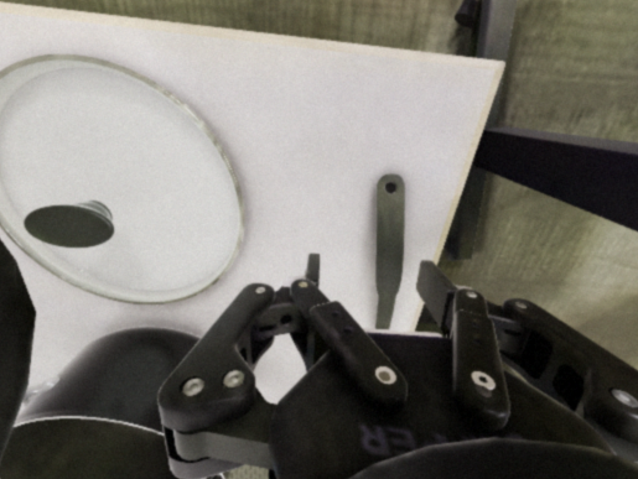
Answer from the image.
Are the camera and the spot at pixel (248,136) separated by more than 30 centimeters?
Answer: Nope
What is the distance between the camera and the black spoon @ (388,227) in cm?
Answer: 24.0 centimeters
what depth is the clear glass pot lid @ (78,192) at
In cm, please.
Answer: 20.8 centimeters
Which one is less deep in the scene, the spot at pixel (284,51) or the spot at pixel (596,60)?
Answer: The spot at pixel (284,51)
